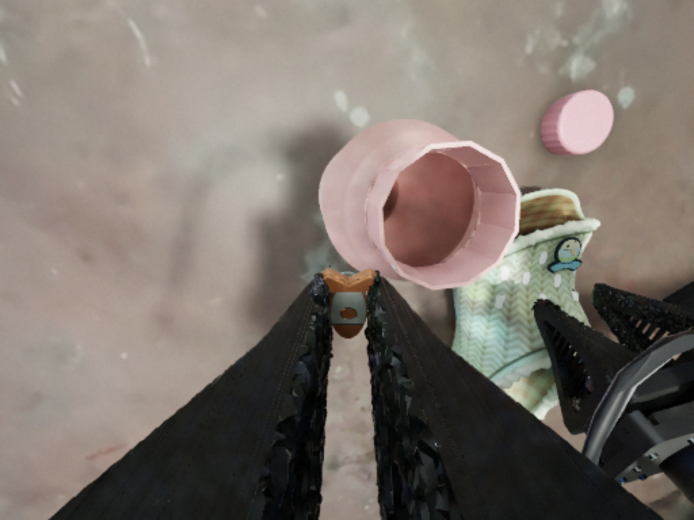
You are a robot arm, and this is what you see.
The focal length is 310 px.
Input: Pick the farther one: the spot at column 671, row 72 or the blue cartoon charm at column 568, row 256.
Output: spot at column 671, row 72
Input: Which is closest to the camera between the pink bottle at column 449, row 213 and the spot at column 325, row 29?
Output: pink bottle at column 449, row 213
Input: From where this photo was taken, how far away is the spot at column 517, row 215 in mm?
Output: 101
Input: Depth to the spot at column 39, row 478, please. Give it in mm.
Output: 336
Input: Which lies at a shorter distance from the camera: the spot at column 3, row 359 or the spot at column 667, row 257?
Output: spot at column 3, row 359
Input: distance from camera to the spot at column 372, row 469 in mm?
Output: 383
